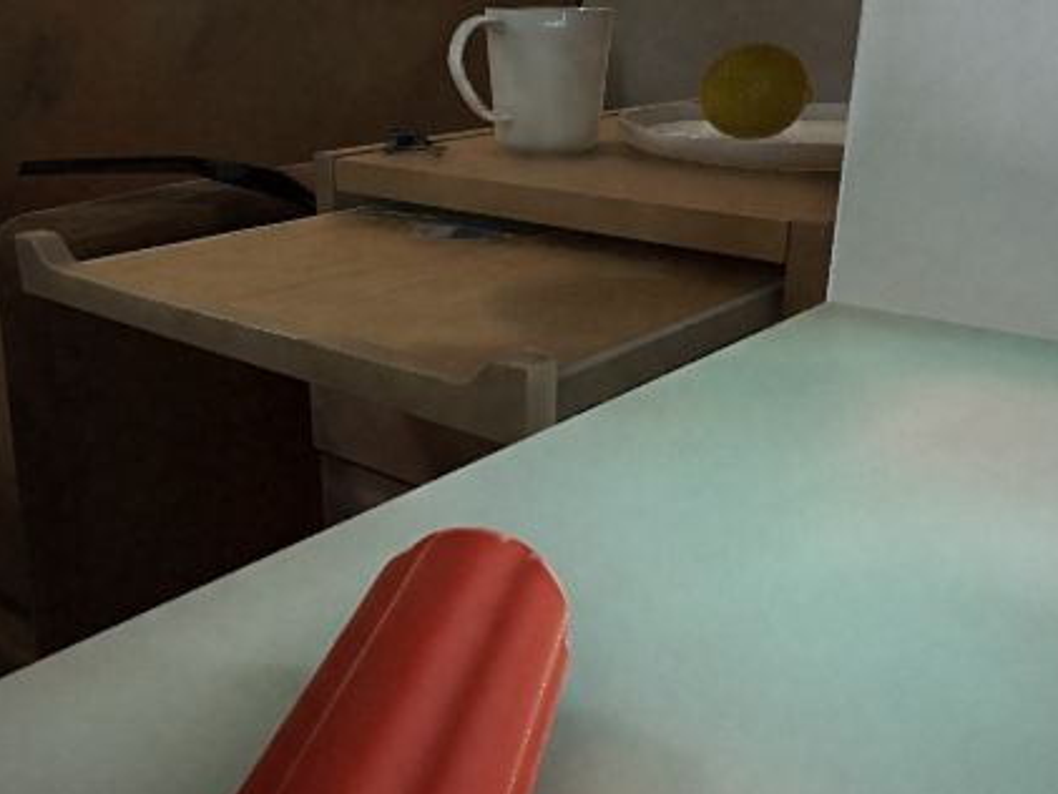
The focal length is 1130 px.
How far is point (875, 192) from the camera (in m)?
0.344
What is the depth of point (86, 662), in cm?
17.2
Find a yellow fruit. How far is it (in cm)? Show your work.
Position in the image: (755, 91)
Edge pixels: (719, 55), (788, 125)
Size in pixels = sqrt((788 - 719)**2 + (125 - 55)**2) = 98 px
True size ~ 6.6 cm
Distance = focal length * true size / size in pixels = 1130 * 6.6 / 98 = 76.1 cm
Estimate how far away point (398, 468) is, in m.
0.838
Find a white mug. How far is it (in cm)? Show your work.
Position in the image: (534, 76)
Edge pixels: (455, 80), (605, 80)
Size in pixels = 605 - 455 = 150 px
True size ~ 11.2 cm
Distance = focal length * true size / size in pixels = 1130 * 11.2 / 150 = 84.4 cm
